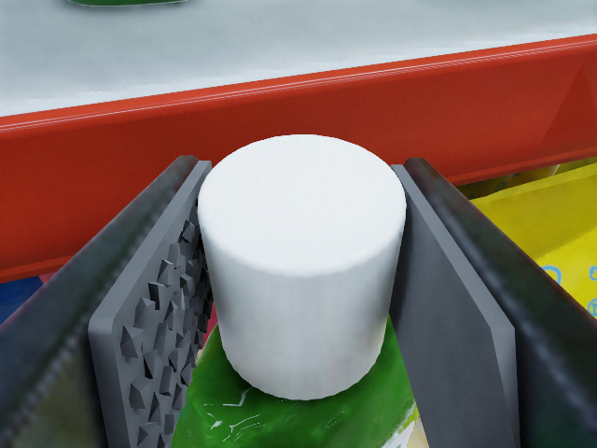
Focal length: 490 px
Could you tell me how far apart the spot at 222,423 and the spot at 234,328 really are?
2.1 cm
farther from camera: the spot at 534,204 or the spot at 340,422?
the spot at 534,204
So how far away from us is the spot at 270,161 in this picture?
7.4 cm
